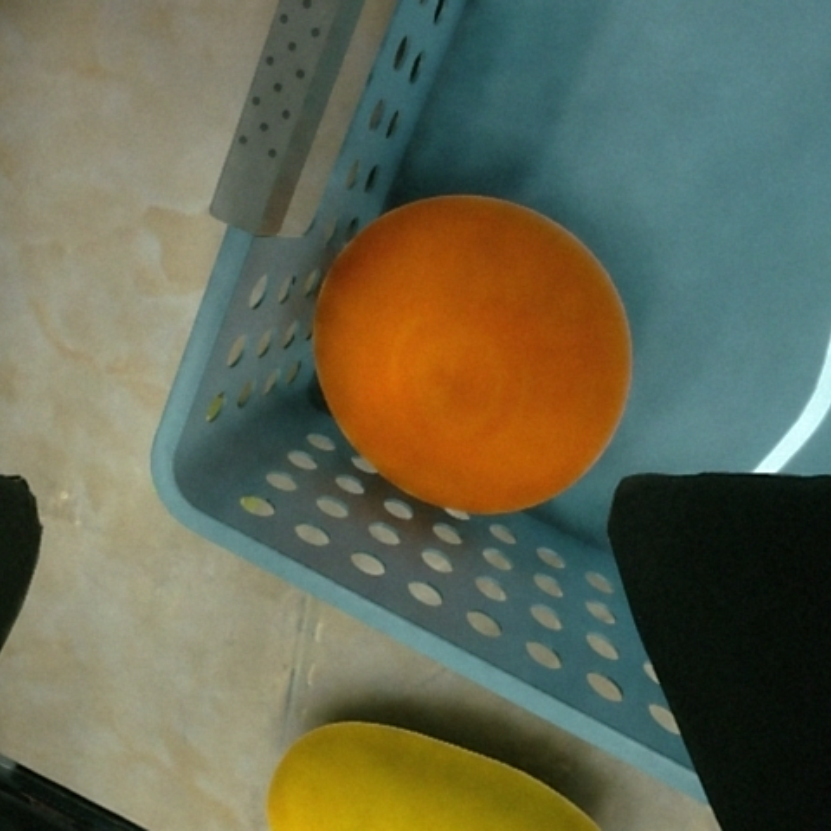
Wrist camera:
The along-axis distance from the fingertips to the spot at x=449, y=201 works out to 4 in.
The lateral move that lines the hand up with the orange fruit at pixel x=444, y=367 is 1 in right.
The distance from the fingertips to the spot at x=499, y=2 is 6 in.
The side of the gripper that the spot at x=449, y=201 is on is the right.
